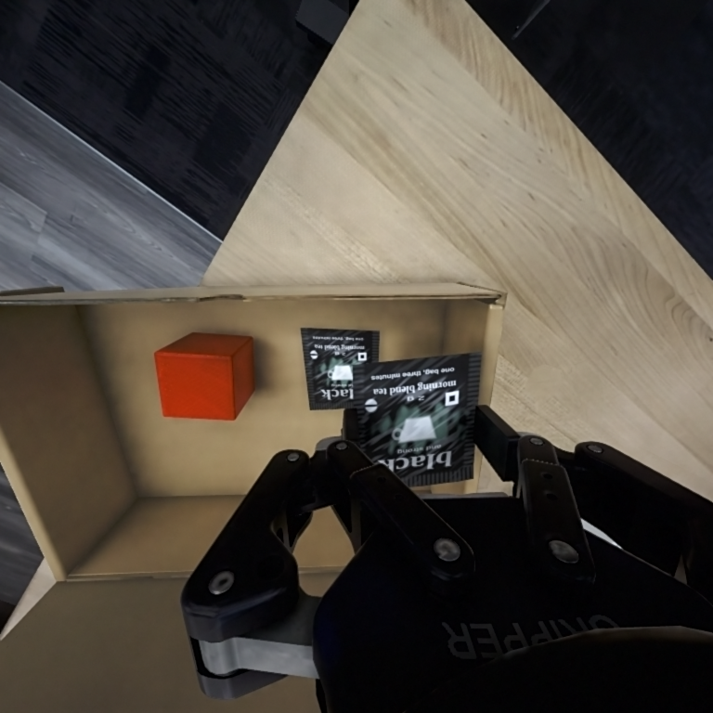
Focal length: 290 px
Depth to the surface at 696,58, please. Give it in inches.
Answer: 35.0 inches from the camera.
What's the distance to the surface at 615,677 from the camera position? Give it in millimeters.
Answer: Roughly 29 millimeters.
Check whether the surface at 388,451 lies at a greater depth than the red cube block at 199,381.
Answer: no
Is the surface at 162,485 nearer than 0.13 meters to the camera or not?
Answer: no
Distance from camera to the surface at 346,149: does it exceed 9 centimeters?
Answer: yes
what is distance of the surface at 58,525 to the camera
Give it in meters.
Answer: Its depth is about 0.221 meters.
